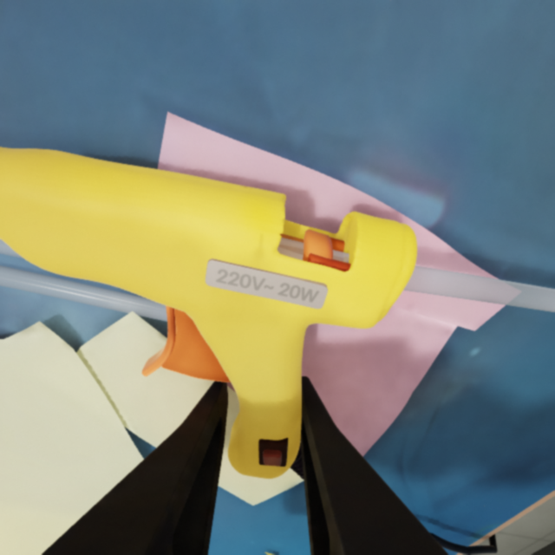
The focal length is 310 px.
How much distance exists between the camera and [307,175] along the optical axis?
104mm

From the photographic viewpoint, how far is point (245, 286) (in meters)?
0.073

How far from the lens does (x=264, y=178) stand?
104mm

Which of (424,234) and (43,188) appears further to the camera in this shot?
(424,234)

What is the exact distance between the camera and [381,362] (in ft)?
0.472

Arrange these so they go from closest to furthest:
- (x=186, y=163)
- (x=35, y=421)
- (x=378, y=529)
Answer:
1. (x=378, y=529)
2. (x=186, y=163)
3. (x=35, y=421)

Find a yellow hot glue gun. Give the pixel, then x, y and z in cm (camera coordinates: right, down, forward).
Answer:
[201,252], at (-1.7, -0.6, 7.0)

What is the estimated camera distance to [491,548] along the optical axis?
9.81 inches

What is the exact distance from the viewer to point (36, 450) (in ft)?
0.521

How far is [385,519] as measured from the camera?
0.063 m

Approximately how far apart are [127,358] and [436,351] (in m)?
0.138

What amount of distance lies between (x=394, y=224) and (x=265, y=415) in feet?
0.231

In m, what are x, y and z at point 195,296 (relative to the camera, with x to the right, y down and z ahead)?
(-0.020, 0.004, 0.075)

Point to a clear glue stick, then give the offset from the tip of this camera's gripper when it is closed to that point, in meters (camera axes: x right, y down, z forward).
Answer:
[151,306], offset (-0.043, -0.034, -0.007)

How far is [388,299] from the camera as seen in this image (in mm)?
77

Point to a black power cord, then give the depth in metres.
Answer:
(454, 546), 0.228 metres

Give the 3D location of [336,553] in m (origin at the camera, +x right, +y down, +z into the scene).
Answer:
(0.012, 0.056, 0.063)

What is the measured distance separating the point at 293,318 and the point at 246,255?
0.022 meters

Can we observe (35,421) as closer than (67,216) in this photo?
No

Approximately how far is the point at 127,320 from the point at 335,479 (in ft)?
0.306
